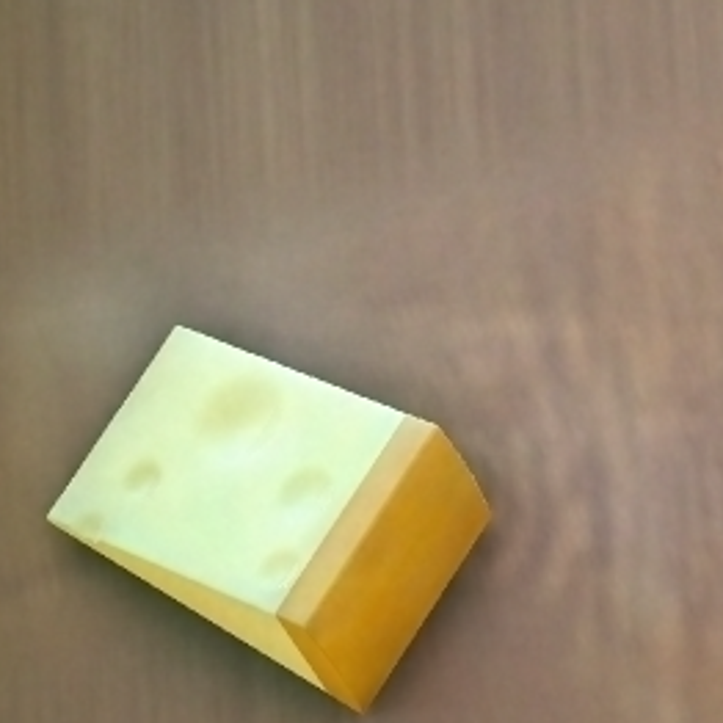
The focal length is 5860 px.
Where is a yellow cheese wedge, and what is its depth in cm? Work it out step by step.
Position in the image: (371, 506)
Endpoints: (124, 400), (441, 595)
Size in the image = sqrt((441 - 124)^2 + (595 - 400)^2) = 372 px
Real size: about 5.7 cm
Depth = focal length * real size / size in the image = 5860 * 5.7 / 372 = 89.8 cm
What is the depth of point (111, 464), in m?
0.887
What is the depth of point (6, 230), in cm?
90.1
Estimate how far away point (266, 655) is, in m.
0.886
